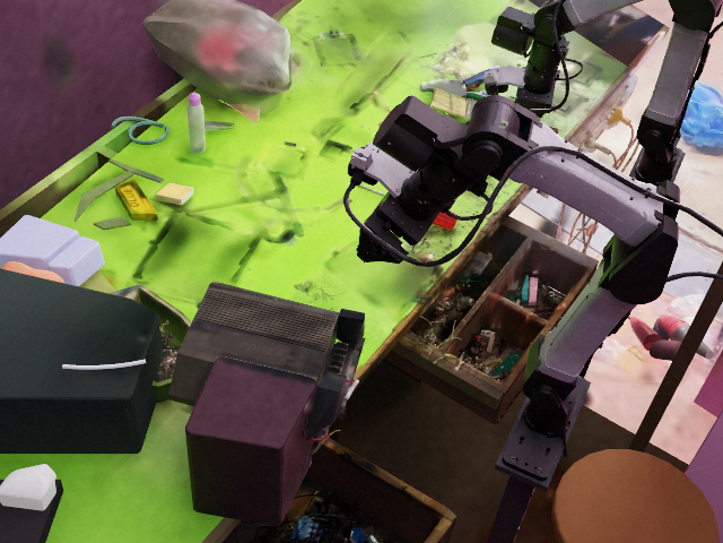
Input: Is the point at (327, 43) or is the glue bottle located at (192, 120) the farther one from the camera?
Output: The point at (327, 43), it's more distant.
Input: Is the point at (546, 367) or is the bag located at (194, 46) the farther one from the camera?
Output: The bag located at (194, 46), it's more distant.
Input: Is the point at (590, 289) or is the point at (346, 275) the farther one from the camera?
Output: The point at (346, 275), it's more distant.
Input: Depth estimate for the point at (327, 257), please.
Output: Its depth is about 1.71m.
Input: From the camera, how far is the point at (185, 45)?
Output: Its depth is about 1.94m.
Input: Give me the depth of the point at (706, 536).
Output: Depth: 1.82m.
